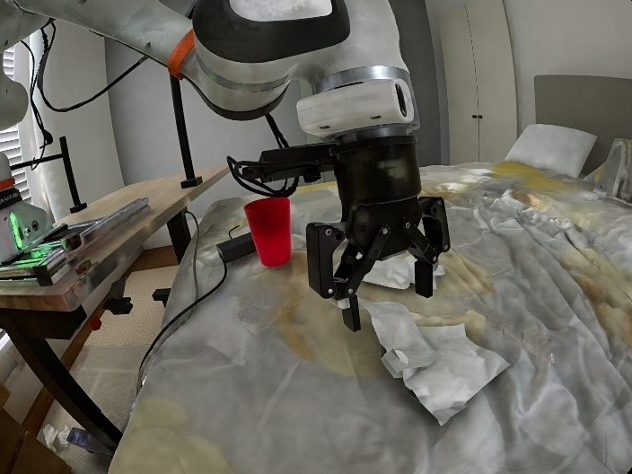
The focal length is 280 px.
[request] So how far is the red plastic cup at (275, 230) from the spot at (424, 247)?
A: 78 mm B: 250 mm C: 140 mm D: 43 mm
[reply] B
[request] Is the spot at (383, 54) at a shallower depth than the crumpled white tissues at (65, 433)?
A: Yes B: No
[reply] A
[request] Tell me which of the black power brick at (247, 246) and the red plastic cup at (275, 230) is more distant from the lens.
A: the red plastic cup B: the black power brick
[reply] B
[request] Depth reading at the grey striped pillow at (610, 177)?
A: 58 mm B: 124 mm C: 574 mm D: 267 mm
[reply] C
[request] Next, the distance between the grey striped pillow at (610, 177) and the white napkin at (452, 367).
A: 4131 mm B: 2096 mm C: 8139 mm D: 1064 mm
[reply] D
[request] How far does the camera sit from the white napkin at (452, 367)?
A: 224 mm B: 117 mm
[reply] A
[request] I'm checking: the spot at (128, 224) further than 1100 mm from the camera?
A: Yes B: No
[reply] B
